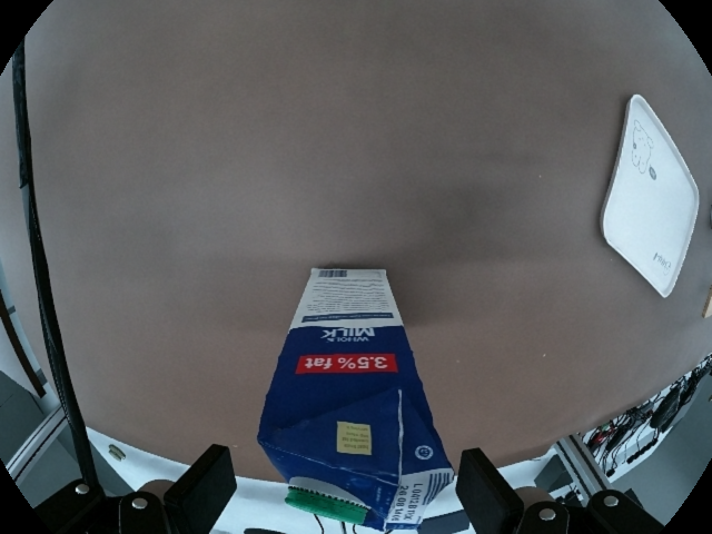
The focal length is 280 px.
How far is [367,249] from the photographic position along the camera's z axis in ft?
0.84

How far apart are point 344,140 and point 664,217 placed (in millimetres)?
497

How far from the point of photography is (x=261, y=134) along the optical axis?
0.22 meters

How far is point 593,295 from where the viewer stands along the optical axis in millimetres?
277

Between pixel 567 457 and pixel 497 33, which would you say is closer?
pixel 497 33

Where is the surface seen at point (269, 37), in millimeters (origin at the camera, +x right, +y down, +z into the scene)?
(-80, -214, 188)

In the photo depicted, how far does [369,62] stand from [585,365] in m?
0.50

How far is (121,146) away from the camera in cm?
21.3

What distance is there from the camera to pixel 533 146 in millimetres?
222

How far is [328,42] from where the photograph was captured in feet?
0.63

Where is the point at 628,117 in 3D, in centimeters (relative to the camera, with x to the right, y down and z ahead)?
(33.5, -18.4, 18.7)

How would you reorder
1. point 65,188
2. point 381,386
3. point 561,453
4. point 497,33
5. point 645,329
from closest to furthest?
point 381,386
point 497,33
point 65,188
point 645,329
point 561,453

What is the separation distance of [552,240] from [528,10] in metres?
0.27

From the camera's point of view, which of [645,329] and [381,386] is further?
[645,329]

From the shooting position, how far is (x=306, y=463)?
0.253 feet

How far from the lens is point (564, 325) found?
289 millimetres

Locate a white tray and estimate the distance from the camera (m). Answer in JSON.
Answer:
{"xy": [653, 203], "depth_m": 0.230}

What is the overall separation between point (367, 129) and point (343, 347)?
0.18 meters
